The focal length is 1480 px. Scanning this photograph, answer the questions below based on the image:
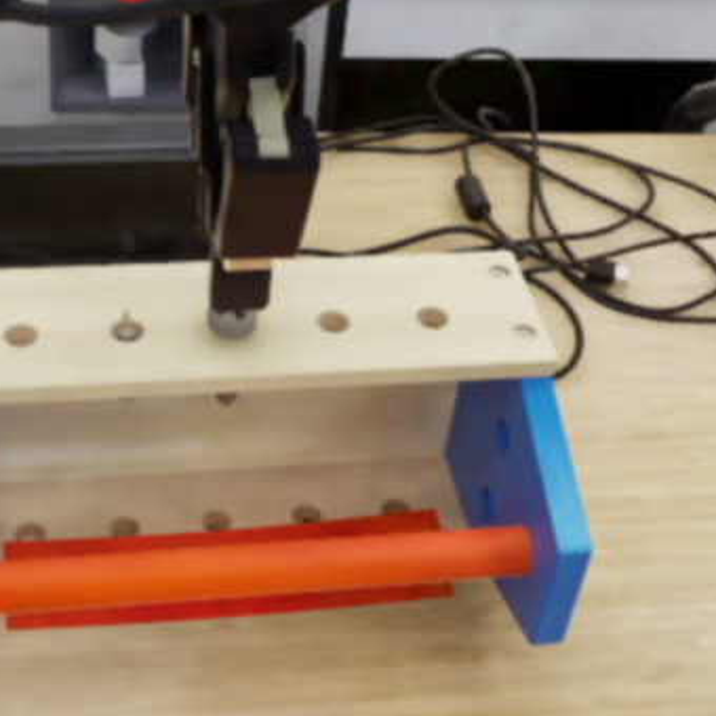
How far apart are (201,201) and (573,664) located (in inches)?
9.77

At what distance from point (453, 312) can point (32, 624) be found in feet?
0.702

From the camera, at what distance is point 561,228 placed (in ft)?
2.797

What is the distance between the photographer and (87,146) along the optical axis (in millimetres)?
747

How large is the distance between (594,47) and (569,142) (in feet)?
0.632

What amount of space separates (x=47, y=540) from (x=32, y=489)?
0.030 meters

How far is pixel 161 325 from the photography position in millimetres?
568

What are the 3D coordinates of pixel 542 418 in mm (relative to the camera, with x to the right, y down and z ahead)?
(71, 23, 576)

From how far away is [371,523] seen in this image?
2.158 ft

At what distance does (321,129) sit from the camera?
42.63 inches

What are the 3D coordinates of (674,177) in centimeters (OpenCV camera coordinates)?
(19.1, -10.9, 89.8)

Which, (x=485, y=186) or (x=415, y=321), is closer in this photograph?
(x=415, y=321)

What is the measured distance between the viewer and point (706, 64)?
112.0cm

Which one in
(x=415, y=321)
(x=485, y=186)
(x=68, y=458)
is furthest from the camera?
(x=485, y=186)

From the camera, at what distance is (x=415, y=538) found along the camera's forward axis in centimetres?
57.4

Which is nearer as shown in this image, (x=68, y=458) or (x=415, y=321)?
(x=415, y=321)

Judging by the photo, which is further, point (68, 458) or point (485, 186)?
point (485, 186)

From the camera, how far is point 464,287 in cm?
60.6

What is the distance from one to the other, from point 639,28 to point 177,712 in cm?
68.1

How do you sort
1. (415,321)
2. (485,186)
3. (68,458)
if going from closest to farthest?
(415,321) < (68,458) < (485,186)

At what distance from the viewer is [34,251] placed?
0.770m

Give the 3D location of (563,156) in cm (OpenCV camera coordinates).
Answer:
(12.5, -12.3, 90.8)

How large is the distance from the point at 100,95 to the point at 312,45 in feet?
0.511
